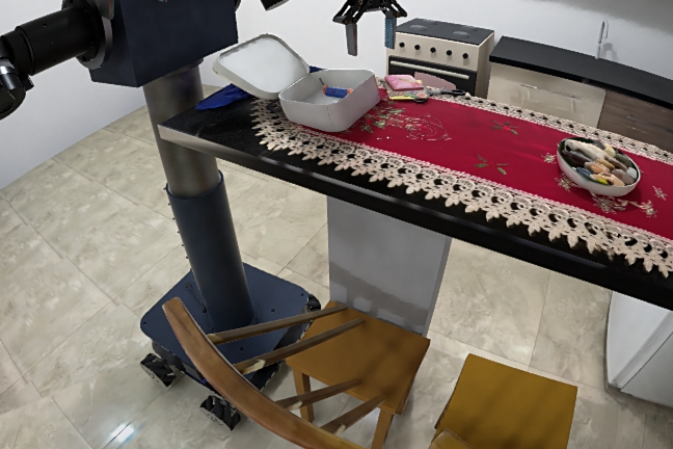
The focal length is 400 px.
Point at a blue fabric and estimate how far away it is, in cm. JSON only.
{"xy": [232, 90], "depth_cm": 81.7}
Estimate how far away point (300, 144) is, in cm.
61.7
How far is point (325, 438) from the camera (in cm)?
38.1
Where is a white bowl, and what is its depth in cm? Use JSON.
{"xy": [602, 186], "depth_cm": 44.1}
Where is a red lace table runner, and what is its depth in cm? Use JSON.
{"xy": [670, 209], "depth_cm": 41.4}
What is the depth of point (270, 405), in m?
0.420
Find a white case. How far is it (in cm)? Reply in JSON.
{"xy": [280, 67], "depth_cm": 75.8}
